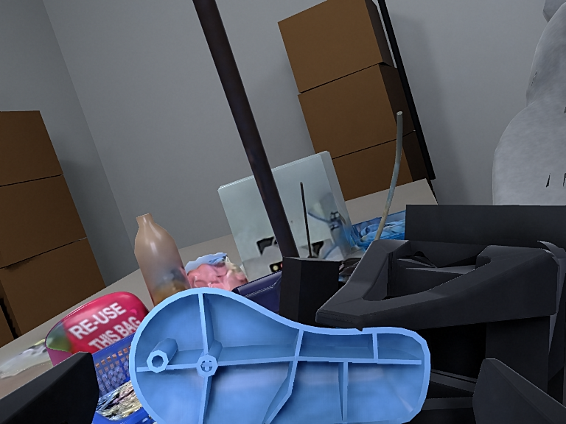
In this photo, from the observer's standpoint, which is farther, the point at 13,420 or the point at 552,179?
the point at 552,179

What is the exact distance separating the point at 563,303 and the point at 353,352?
97 millimetres

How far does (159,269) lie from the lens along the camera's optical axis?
3.027 ft

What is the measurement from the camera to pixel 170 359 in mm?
124

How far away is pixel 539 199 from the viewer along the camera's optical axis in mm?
290

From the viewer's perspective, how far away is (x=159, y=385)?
126 mm

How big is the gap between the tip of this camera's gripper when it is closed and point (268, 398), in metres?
0.02

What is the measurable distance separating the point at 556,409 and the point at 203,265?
38.50 inches

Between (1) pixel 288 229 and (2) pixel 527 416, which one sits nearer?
(2) pixel 527 416

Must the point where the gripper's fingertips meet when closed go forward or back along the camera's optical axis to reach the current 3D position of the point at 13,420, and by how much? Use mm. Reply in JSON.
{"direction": "back", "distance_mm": 31}

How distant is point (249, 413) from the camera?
125 millimetres

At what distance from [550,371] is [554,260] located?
4.7 centimetres

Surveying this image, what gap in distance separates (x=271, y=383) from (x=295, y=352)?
16 mm

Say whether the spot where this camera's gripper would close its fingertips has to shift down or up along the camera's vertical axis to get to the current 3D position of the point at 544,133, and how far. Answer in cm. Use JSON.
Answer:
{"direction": "up", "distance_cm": 9.1}

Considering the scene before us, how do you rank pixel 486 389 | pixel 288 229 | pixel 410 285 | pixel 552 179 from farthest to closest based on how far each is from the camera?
pixel 288 229, pixel 552 179, pixel 410 285, pixel 486 389

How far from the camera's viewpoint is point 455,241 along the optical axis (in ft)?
0.66

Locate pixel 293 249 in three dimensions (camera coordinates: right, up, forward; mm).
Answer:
(14, -50, 643)

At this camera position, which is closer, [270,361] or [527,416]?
[527,416]

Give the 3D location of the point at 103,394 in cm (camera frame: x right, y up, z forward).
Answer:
(-26.5, -27.1, 71.5)

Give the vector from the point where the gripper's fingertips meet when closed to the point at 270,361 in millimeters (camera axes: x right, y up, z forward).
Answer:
(-3, 1, 8)

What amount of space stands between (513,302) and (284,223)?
486mm

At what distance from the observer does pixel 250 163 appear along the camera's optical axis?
0.58 m

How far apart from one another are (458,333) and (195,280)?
33.32 inches

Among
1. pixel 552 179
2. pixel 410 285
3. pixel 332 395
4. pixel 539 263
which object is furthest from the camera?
pixel 552 179

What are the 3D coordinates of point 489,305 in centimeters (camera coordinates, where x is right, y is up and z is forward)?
(5.9, -2.7, 13.8)

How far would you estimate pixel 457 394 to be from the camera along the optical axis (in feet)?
0.53

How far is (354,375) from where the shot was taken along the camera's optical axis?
12.8cm
